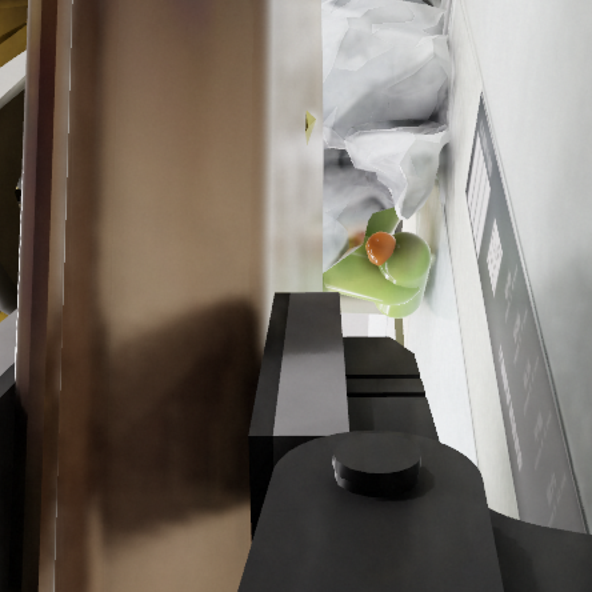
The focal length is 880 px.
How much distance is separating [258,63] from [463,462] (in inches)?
2.28

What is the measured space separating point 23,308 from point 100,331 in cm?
1.6

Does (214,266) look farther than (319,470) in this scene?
Yes

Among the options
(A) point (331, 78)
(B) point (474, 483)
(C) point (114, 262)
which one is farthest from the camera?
(A) point (331, 78)

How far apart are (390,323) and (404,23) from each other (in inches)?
20.70

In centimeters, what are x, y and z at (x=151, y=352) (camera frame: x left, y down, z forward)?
(1.4, 0.5, 8.6)

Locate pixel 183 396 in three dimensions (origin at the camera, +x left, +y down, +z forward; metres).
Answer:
(0.011, 0.010, 0.088)

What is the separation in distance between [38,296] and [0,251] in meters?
0.039

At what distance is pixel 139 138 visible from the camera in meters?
0.086

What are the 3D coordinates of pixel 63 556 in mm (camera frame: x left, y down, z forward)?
(19, 22, 75)

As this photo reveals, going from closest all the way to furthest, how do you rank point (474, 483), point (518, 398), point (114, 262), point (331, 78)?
point (474, 483), point (114, 262), point (518, 398), point (331, 78)

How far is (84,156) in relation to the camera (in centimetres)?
8.0

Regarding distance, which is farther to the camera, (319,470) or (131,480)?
(131,480)

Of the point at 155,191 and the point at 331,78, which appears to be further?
the point at 331,78

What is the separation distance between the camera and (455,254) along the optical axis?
46.1 cm

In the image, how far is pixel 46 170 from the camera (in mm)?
68

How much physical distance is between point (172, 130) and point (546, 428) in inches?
7.97

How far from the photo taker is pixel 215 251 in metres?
0.091

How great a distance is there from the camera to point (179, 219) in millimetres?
88

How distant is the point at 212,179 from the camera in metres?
0.091

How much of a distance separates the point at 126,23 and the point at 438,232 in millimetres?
465

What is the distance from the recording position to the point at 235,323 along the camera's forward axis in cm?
9.2

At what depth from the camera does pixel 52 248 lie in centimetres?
6.8
